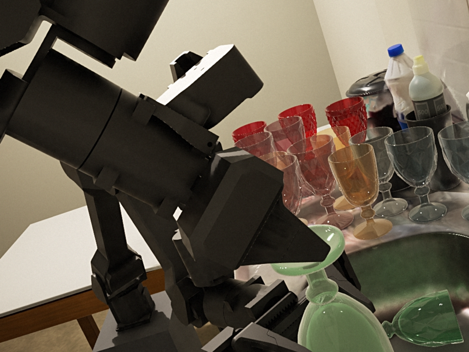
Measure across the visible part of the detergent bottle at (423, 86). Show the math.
Real size ≈ 5.6 cm
Edge pixels: (409, 91), (440, 81)
Size in the image = sqrt((440 - 409)^2 + (91 - 81)^2) = 33 px
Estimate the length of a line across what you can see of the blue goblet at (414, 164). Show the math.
Real size ≈ 16.6 cm
Edge pixels: (406, 128), (429, 221)
Size in the image = sqrt((429 - 406)^2 + (221 - 128)^2) = 96 px
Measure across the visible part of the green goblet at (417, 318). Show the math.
Real size ≈ 7.0 cm
Edge pixels: (412, 300), (426, 346)
Size in the image = sqrt((426 - 412)^2 + (346 - 300)^2) = 48 px
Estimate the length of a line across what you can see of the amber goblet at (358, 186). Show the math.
Real size ≈ 16.9 cm
Edge pixels: (348, 146), (371, 239)
Size in the image = sqrt((371 - 348)^2 + (239 - 146)^2) = 96 px
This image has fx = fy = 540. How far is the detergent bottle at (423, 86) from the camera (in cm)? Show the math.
Depth = focal length * real size / size in the image = 540 * 5.6 / 33 = 91.6 cm
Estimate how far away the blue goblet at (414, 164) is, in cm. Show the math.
Depth = focal length * real size / size in the image = 540 * 16.6 / 96 = 93.4 cm
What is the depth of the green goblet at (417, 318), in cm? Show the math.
Depth = focal length * real size / size in the image = 540 * 7.0 / 48 = 78.8 cm
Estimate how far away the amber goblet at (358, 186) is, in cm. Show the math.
Depth = focal length * real size / size in the image = 540 * 16.9 / 96 = 95.1 cm
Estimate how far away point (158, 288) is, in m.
1.53
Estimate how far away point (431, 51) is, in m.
1.22
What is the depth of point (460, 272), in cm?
89.9
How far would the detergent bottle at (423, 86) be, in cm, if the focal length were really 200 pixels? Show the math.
Depth = focal length * real size / size in the image = 200 * 5.6 / 33 = 33.9 cm
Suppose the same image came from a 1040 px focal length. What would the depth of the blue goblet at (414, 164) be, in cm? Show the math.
Depth = focal length * real size / size in the image = 1040 * 16.6 / 96 = 179.8 cm
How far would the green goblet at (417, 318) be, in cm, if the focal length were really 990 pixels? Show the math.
Depth = focal length * real size / size in the image = 990 * 7.0 / 48 = 144.4 cm
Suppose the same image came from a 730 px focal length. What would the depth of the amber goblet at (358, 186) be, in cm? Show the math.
Depth = focal length * real size / size in the image = 730 * 16.9 / 96 = 128.5 cm
